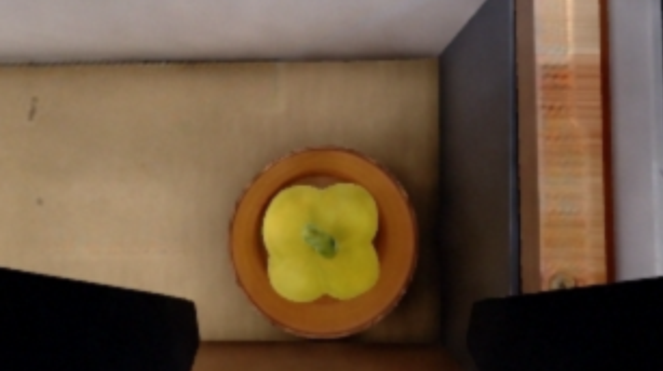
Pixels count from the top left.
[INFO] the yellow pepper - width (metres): 0.038
